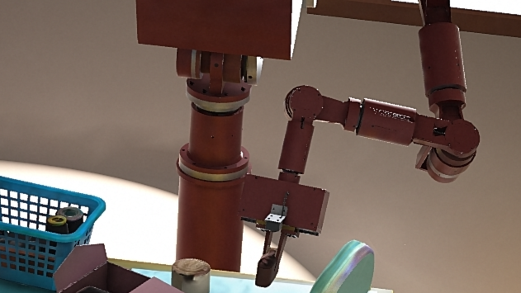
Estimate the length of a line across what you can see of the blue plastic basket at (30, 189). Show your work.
True size ≈ 18.7 cm
Edge pixels: (23, 284), (44, 184)
Size in pixels = √((44 − 23)² + (284 − 184)²) = 102 px
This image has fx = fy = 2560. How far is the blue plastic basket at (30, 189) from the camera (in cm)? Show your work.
Depth = focal length × true size / size in pixels = 2560 × 18.7 / 102 = 469.3 cm
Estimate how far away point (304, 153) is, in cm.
437.8
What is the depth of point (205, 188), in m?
4.888
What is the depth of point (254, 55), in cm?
469.6
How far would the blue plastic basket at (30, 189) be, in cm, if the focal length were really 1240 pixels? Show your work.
Depth = focal length × true size / size in pixels = 1240 × 18.7 / 102 = 227.3 cm
